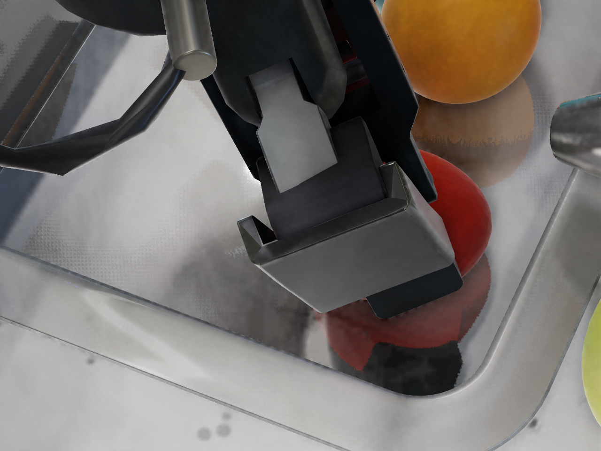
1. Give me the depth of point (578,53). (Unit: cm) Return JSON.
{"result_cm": 56}
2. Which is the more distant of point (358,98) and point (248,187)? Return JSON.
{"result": "point (248,187)"}
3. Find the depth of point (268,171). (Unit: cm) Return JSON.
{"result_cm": 41}
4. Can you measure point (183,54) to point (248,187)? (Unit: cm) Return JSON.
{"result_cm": 20}
